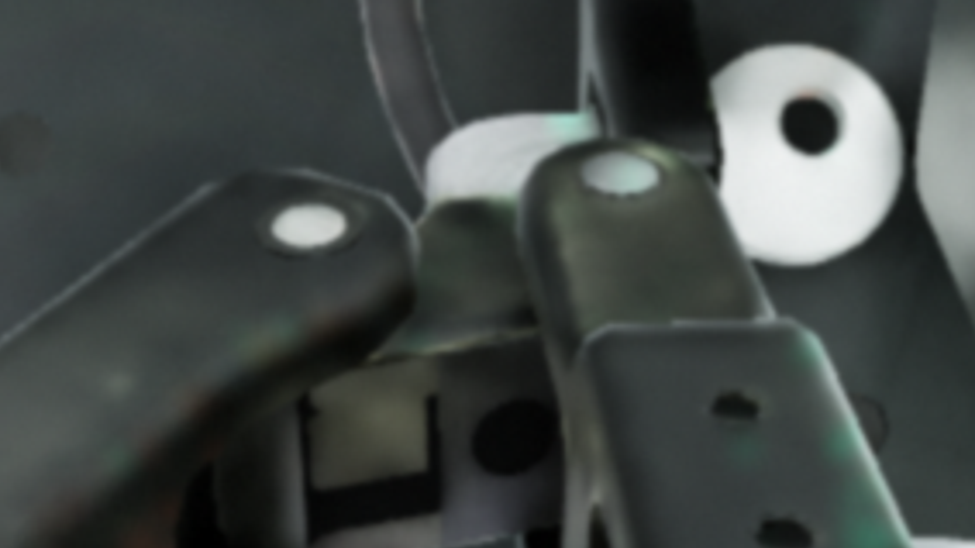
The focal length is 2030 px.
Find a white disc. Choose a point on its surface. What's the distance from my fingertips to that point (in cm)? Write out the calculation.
Where the fingertips would meet: pixel (795, 51), depth ≈ 16.6 cm
White disc: pixel (780, 194), depth ≈ 17.4 cm
Ahead = object depth − fingertip depth = 17.4 − 16.6 = 0.8 cm
Right of the fingertips ≈ 0.0 cm
Down from the fingertips ≈ 1.2 cm
Distance = √(ahead² + right² + down²) = √(0.8² + 0.0² + 1.2²) = 1.4 cm
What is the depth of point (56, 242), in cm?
17.5
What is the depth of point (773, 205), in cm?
17.4
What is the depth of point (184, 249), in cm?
11.2
